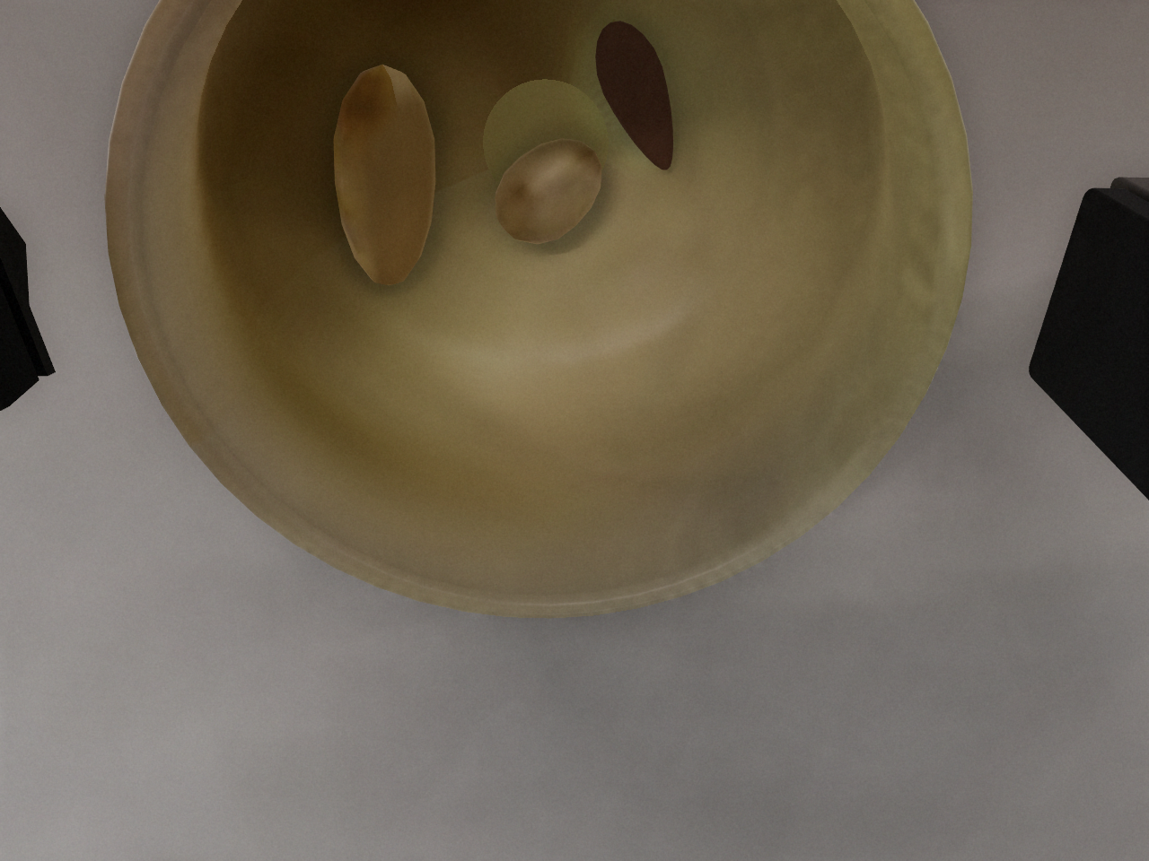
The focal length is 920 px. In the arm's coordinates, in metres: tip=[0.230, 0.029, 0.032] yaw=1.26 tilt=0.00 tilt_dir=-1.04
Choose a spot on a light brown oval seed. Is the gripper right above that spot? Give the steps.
Light brown oval seed: pixel (540, 186)
Going straight down, the gripper lands at: (549, 181)
Gap right in the image ≈ -0.001 m
Gap up in the image ≈ -0.001 m
Image right, in the arm's axes = (cos(yaw), sin(yaw)) = (cos(1.26), sin(1.26)) = (0.306, 0.952)
Image up, in the arm's axes = (-sin(yaw), cos(yaw)) = (-0.952, 0.306)
Move = gap right · image right + gap up · image up = -0.001 · (0.306, 0.952) + (-0.001) · (-0.952, 0.306) = (0.001, -0.001) m
Goal = tip + move = (0.230, 0.029) + (0.001, -0.001) = (0.231, 0.028) m
Distance to move = √(0.001² + (-0.001)²) = 0.001 m
Lined up (within 0.02 m)? 0.001 < 0.02, so yes
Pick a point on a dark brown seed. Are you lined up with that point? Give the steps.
Dark brown seed: pixel (644, 79)
Going straight down, the gripper lands at: (549, 181)
Gap right in the image ≈ 0.011 m
Gap up in the image ≈ 0.011 m
Image right, in the arm's axes = (cos(yaw), sin(yaw)) = (cos(1.26), sin(1.26)) = (0.306, 0.952)
Image up, in the arm's axes = (-sin(yaw), cos(yaw)) = (-0.952, 0.306)
Move = gap right · image right + gap up · image up = 0.011 · (0.306, 0.952) + 0.011 · (-0.952, 0.306) = (-0.007, 0.014) m
Goal = tip + move = (0.230, 0.029) + (-0.007, 0.014) = (0.223, 0.043) m
Distance to move = √((-0.007)² + 0.014²) = 0.016 m
Lined up (within 0.02 m)? 0.016 < 0.02, so yes
